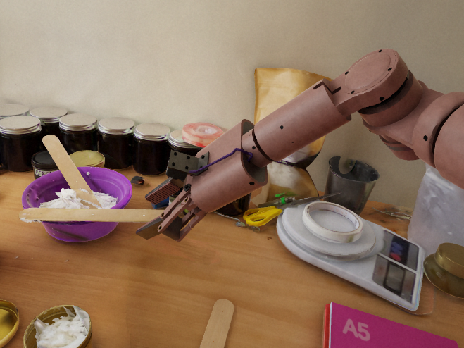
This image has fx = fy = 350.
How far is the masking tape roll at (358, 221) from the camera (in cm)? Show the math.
Real size: about 9.1 cm
Edge pixels: (303, 213), (361, 231)
Apparent size = sqrt((361 - 303)^2 + (231 - 213)^2) = 61 px
Distance = focal length * real size / apparent size = 350 * 9.1 / 61 = 52.2 cm
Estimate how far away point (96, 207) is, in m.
0.56
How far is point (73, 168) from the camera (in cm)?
60.0
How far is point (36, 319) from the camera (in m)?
0.37
